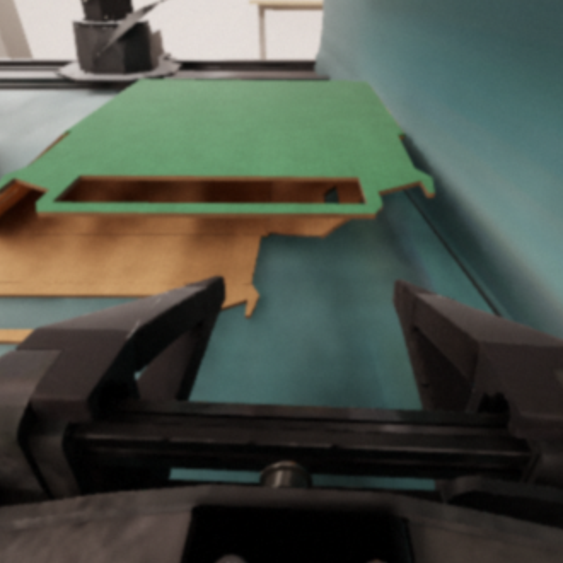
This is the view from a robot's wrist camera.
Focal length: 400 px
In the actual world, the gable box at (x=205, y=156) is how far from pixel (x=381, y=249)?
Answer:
14.5 centimeters
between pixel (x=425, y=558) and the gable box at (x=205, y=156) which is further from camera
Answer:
the gable box at (x=205, y=156)
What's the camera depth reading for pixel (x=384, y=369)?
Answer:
21.0 centimeters
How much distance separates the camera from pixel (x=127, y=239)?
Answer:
30.6 centimeters
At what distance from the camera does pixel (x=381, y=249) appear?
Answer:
29.7 centimeters
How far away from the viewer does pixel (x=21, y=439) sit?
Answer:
7.9 centimeters
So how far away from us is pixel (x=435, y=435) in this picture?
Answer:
8.3 centimeters
